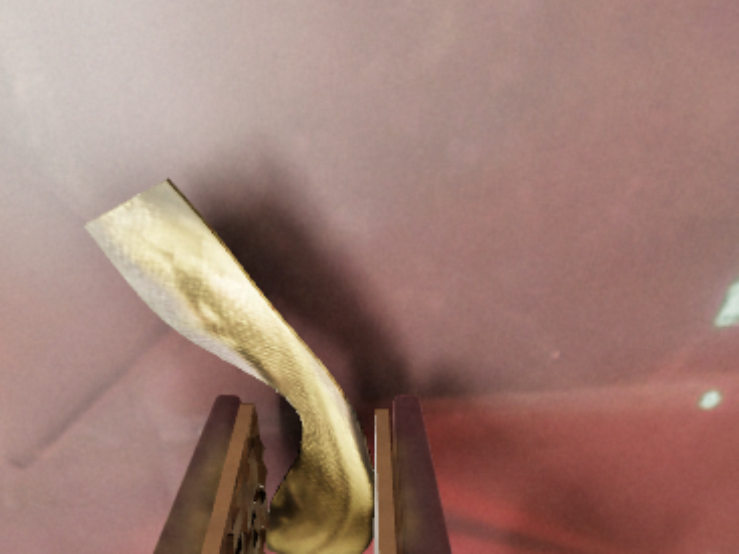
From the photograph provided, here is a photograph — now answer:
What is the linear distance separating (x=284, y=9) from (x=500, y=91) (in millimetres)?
30

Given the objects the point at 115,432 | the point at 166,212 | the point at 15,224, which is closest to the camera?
the point at 166,212

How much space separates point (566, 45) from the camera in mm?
81

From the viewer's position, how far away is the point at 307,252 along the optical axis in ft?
0.31

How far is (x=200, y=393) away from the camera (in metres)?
0.11

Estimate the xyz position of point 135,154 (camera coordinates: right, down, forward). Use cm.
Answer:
(-3.3, -1.7, 8.7)

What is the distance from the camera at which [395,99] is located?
3.30 inches

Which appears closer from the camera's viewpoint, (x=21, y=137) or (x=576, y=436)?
(x=21, y=137)

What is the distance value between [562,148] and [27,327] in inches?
3.52

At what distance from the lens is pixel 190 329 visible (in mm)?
81

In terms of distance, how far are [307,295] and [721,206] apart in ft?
0.21

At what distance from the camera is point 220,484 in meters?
0.08

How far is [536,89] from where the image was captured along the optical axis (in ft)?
0.27

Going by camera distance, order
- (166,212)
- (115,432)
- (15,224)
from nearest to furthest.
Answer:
(166,212) → (15,224) → (115,432)

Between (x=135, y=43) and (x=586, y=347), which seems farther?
(x=586, y=347)

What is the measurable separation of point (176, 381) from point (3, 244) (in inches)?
1.37

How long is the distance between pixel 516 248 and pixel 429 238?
0.53 inches

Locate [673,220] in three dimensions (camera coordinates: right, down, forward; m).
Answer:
(0.046, -0.008, 0.093)

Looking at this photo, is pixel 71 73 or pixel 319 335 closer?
pixel 71 73

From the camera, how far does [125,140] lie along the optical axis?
8.6 centimetres

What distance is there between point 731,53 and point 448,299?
5.1 centimetres

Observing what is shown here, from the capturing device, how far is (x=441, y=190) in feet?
0.30

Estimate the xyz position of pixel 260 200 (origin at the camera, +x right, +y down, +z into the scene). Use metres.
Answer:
(-0.016, -0.011, 0.091)
